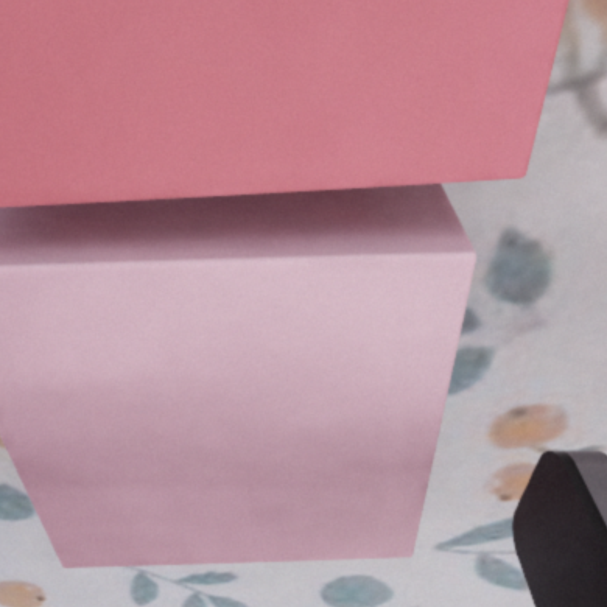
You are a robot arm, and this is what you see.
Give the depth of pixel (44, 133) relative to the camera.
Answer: approx. 0.063 m
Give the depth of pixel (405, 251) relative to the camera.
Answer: approx. 0.076 m
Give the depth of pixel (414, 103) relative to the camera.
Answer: approx. 0.064 m
